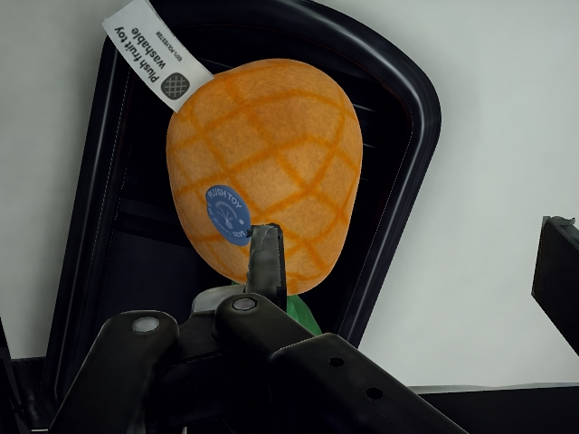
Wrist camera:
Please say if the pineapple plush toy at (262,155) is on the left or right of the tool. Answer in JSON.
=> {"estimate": "left"}
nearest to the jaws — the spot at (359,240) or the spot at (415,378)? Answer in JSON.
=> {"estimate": "spot at (359,240)"}
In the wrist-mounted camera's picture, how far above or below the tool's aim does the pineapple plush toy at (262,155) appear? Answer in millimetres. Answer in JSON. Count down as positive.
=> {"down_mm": -8}
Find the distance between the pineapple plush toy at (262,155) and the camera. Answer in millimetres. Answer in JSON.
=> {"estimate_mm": 230}
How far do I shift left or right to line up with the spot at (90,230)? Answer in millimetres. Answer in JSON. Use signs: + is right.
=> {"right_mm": -121}
